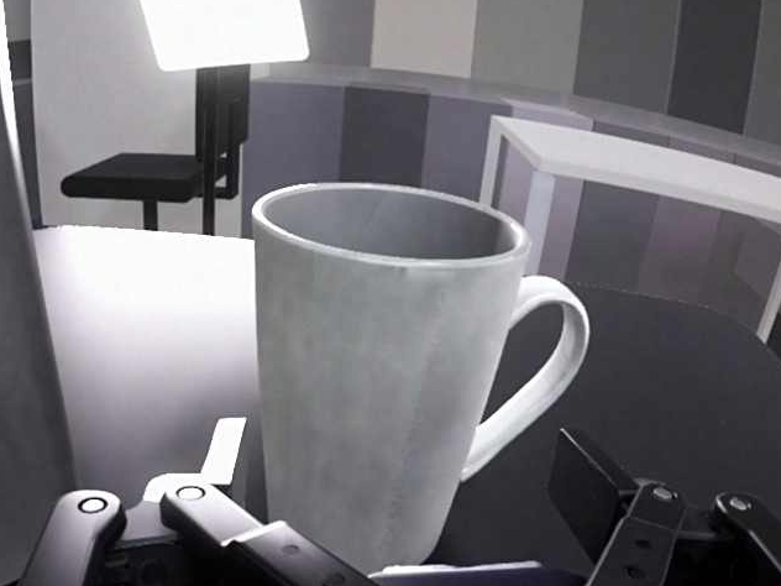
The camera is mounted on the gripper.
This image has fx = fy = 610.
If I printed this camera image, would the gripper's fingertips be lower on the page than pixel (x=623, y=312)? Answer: Yes.
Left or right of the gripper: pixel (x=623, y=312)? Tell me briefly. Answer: Right, that's it.
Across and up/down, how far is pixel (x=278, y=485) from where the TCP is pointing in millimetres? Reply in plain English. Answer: 35 mm to the left and 29 mm down in the tool frame.
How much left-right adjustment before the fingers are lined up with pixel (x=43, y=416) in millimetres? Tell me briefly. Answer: For pixel (x=43, y=416): 112 mm to the left.
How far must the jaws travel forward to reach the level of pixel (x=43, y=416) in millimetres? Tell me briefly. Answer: 17 mm more.
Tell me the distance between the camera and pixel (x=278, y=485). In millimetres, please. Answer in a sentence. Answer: It's about 205 mm away.
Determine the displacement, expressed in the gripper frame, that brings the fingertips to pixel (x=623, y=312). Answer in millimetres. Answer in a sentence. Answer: In the end effector's own frame, reaching pixel (x=623, y=312) takes a move of 235 mm to the right, 26 mm down and 279 mm forward.
